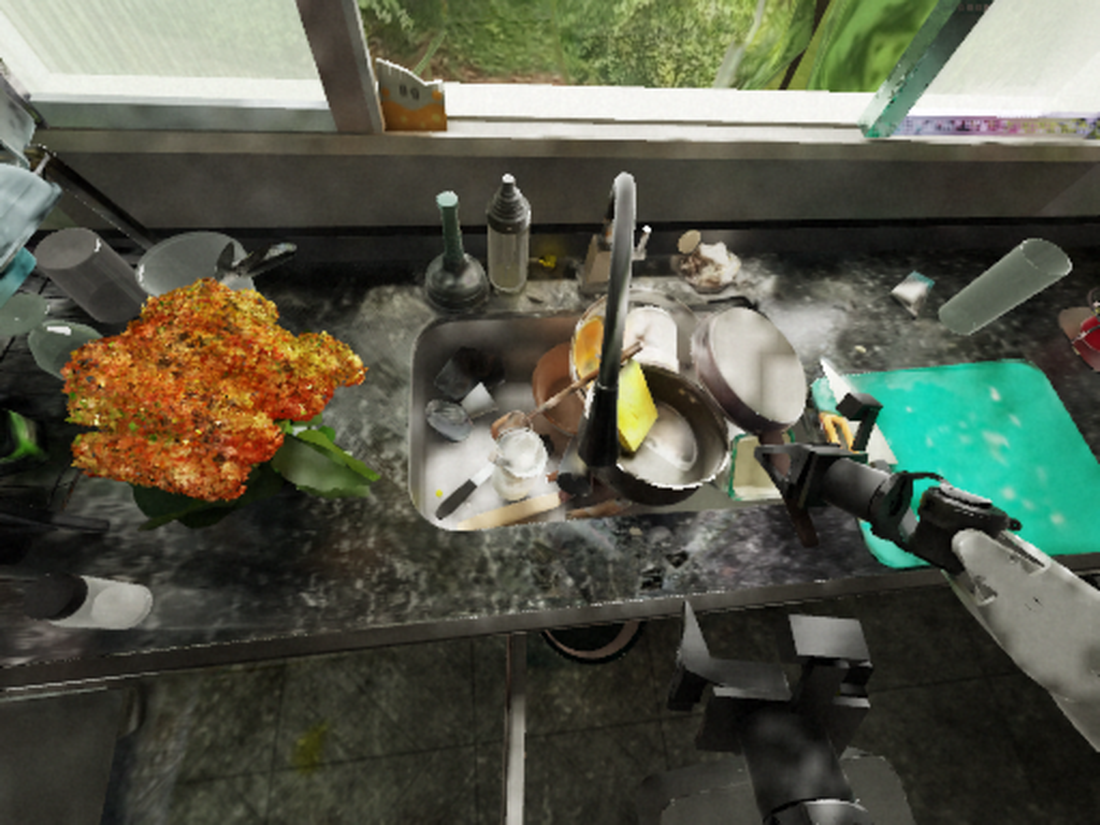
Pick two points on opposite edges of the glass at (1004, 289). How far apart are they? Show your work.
Real span ≈ 6.7 cm
Edge pixels: (990, 268), (1015, 306)
Span in the image = sqrt((1015 - 990)^2 + (306 - 268)^2) = 45 px
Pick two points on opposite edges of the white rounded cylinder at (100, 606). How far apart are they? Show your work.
Real span ≈ 4.6 cm
Edge pixels: (100, 627), (102, 580)
Span in the image = sqrt((102 - 100)^2 + (627 - 580)^2) = 47 px
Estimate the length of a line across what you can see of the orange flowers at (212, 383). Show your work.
Real span ≈ 22.2 cm
Edge pixels: (194, 283), (236, 509)
Span in the image = sqrt((236 - 194)^2 + (509 - 283)^2) = 230 px
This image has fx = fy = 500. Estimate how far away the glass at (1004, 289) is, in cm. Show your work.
Distance from the camera = focal length * real span / span in the image = 500 * 6.7 / 45 = 74.4 cm
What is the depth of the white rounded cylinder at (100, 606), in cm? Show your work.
Distance from the camera = focal length * real span / span in the image = 500 * 4.6 / 47 = 48.9 cm
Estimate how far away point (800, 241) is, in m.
0.823
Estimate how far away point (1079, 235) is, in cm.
88.2
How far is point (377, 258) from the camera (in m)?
0.760
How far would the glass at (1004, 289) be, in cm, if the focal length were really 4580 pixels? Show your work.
Distance from the camera = focal length * real span / span in the image = 4580 * 6.7 / 45 = 681.9 cm
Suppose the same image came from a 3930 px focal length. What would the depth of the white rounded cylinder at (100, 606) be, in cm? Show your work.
Distance from the camera = focal length * real span / span in the image = 3930 * 4.6 / 47 = 384.6 cm
